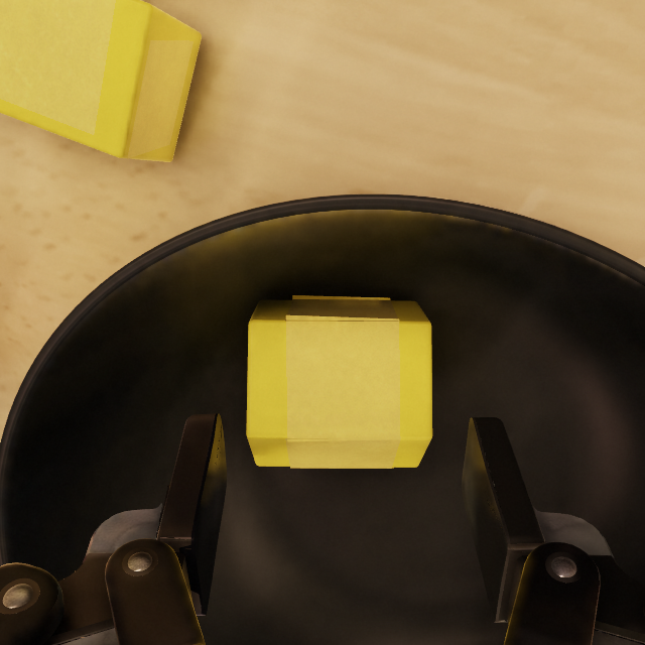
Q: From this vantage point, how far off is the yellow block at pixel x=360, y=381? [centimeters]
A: 15.9 centimeters
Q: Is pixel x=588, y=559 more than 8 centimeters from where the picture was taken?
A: yep
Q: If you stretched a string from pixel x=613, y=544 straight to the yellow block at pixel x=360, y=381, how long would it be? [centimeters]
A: 8.9 centimeters
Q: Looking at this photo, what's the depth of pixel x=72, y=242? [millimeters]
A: 209 millimeters
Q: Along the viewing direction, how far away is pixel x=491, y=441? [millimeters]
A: 153 millimeters
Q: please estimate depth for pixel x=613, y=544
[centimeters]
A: 19.5 centimeters
